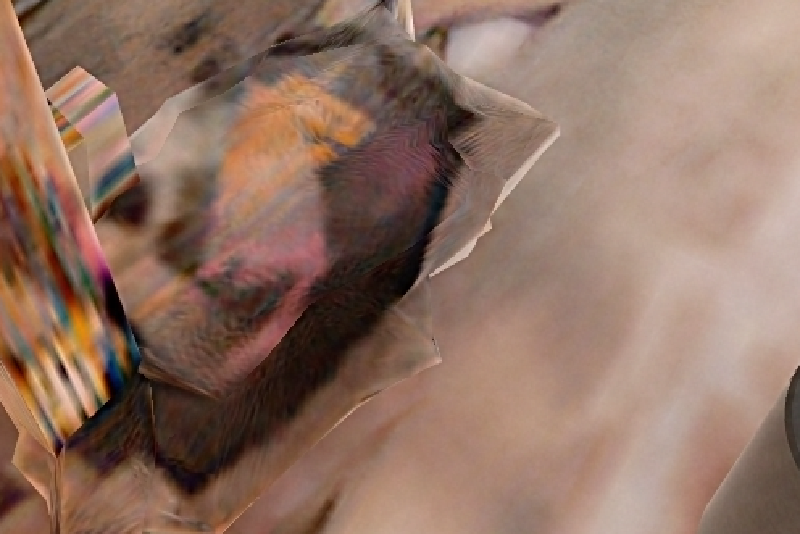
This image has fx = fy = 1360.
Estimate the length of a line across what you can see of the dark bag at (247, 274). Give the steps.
Real size: about 19.6 cm
Edge pixels: (135, 132), (354, 409)
Size in the image = sqrt((354 - 135)^2 + (409 - 132)^2) = 353 px
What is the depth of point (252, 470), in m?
0.657
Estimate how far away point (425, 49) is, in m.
0.770
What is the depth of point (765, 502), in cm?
61.2
